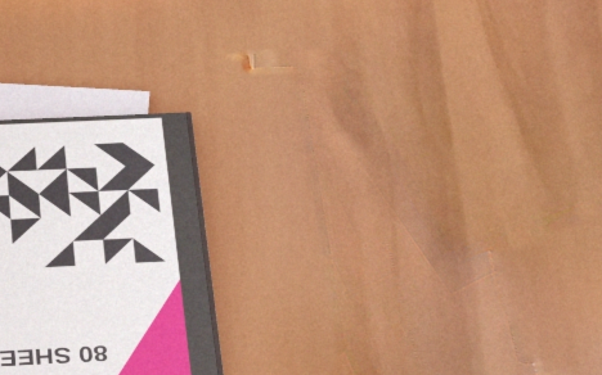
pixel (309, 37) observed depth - 2.06 m
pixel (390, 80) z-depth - 2.04 m
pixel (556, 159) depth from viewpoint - 2.01 m
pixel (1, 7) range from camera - 2.05 m
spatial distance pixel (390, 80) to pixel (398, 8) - 0.07 m
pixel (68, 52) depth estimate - 2.03 m
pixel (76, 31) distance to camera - 2.04 m
